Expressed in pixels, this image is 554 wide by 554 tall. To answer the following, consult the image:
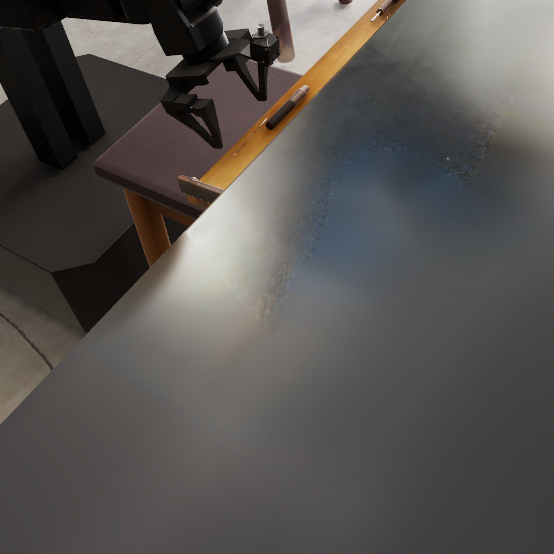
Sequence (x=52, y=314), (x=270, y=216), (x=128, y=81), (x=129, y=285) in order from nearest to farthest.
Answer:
(x=270, y=216) → (x=129, y=285) → (x=52, y=314) → (x=128, y=81)

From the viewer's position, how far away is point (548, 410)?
516 millimetres

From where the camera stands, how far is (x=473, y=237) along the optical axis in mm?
626

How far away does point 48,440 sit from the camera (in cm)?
55.6

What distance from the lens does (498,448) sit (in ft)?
1.650

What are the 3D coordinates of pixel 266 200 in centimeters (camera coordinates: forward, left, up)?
(68.9, 1.0, 7.2)

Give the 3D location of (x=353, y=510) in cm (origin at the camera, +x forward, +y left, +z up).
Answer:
(48.9, -5.1, -15.7)

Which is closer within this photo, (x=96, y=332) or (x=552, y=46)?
(x=96, y=332)

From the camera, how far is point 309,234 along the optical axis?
0.654m

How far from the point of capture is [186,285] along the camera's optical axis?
25.02 inches

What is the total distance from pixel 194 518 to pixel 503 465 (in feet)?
0.701

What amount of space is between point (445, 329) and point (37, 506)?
13.02 inches

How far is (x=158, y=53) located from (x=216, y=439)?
2.038 m

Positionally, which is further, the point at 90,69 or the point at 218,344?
the point at 90,69

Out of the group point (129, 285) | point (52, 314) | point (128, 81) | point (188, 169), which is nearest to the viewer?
point (188, 169)

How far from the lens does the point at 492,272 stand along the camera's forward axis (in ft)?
1.967

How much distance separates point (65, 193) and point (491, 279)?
3.941ft

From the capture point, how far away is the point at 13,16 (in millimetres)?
903

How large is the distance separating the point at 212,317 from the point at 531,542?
0.293 meters

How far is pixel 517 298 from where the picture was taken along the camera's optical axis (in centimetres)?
58.0

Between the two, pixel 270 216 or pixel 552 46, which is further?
pixel 552 46

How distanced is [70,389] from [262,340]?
0.158 m

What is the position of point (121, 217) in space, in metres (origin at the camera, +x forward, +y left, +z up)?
(1.523, 0.325, 0.124)
